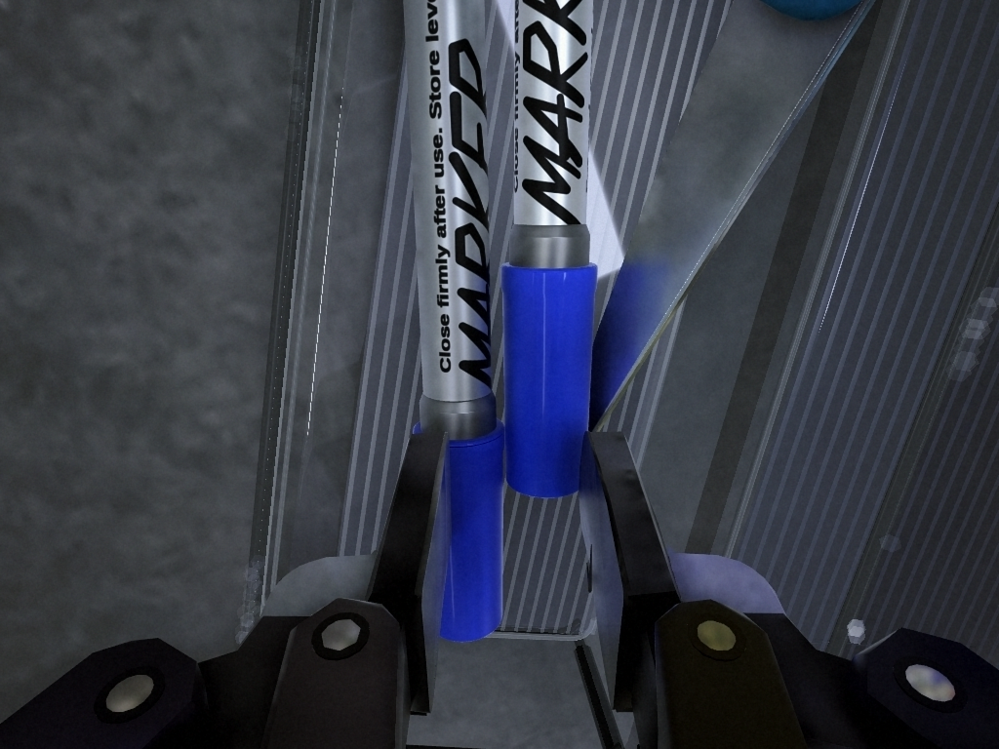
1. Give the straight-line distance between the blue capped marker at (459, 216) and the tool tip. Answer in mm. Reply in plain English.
Around 46 mm to the blue capped marker at (459, 216).
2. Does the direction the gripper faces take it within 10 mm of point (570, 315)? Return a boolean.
False
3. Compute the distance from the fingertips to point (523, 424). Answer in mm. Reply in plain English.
It measures 10 mm.
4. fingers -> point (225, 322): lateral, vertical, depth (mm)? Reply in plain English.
About 57 mm left, 21 mm up and 24 mm forward.
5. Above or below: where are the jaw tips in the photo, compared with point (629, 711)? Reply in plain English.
In the photo, the jaw tips are above point (629, 711).
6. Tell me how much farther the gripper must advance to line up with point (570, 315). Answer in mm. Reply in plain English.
Point (570, 315): 9 mm.
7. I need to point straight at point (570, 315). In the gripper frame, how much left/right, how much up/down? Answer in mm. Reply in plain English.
The sideways and vertical offset from the gripper's axis to point (570, 315) is 9 mm right and 28 mm up.
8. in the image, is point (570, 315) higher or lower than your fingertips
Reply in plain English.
In the image, point (570, 315) appears higher than the fingertips.
